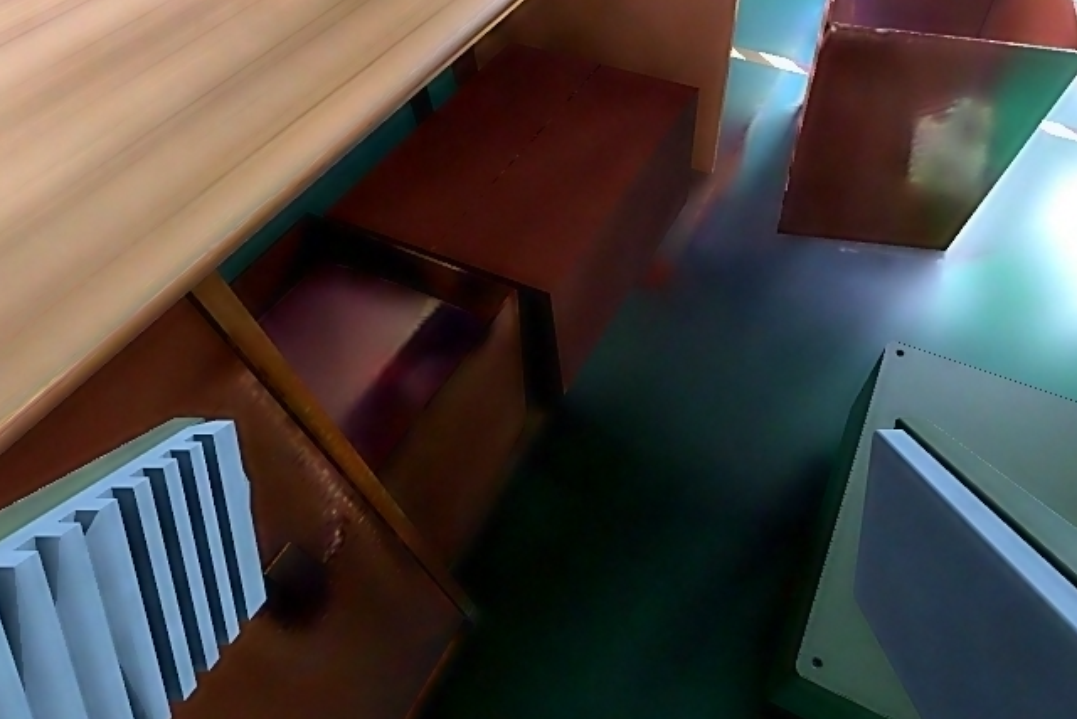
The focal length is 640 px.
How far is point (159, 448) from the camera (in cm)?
6.6
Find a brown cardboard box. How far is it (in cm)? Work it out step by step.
Position in the image: (933, 68)
Opposite edges: (818, 41), (1064, 92)
Size in the image = √((1064 − 818)² + (92 − 41)²) = 251 px
Real size ≈ 38.8 cm
Depth = focal length × real size ÷ size in the image = 640 × 38.8 ÷ 251 = 98.9 cm
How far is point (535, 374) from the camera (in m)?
1.193
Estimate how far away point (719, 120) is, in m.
1.453
